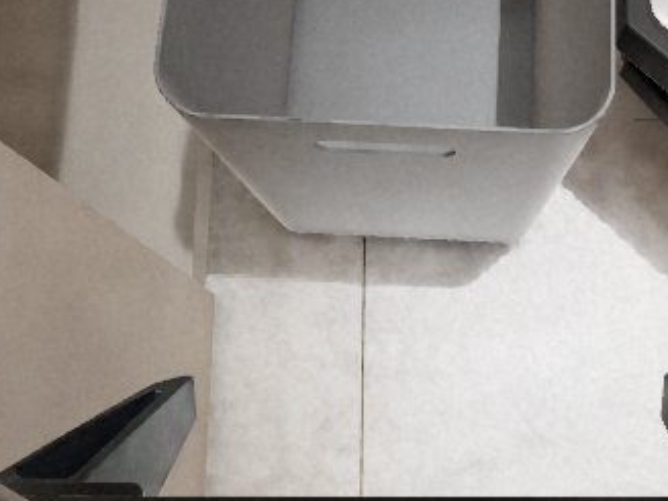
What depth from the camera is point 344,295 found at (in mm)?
712

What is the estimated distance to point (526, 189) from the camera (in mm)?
524

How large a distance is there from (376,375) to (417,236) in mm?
127

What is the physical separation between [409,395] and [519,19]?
365 mm

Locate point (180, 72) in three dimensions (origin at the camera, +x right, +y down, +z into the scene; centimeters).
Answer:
(-8.7, -10.4, 48.4)

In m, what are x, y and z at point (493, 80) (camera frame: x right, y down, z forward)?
(0.150, -0.157, 0.729)

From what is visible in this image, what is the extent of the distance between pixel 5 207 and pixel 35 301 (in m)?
0.05

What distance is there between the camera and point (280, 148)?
1.581 ft

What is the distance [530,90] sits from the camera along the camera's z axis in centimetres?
72.3

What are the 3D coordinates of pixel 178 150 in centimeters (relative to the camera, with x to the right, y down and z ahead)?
(-13.1, -8.7, 71.9)

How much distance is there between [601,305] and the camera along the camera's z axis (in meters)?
0.68

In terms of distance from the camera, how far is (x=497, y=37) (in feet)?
2.43

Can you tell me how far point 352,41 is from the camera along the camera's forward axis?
756mm

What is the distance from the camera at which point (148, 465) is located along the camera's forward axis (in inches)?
5.67

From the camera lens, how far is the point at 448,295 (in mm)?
700
